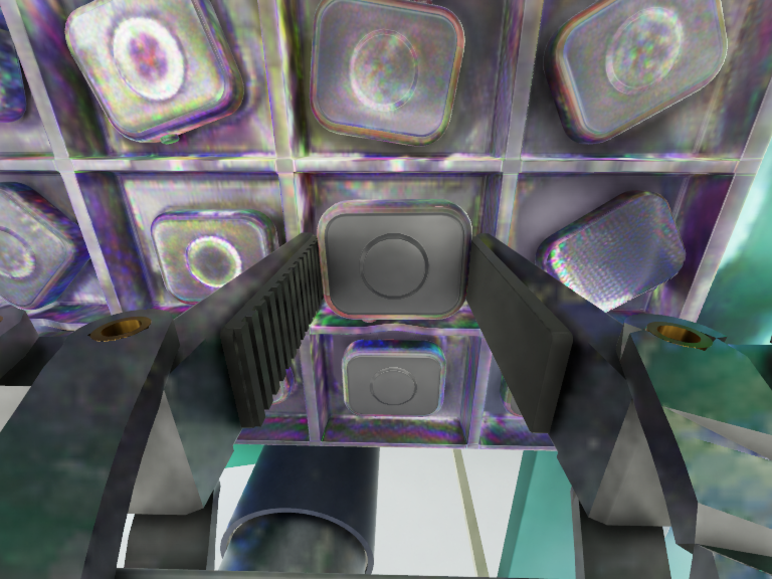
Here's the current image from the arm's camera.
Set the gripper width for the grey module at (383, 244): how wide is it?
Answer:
Around 4.7 cm
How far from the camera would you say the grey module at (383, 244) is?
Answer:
Around 9.8 cm
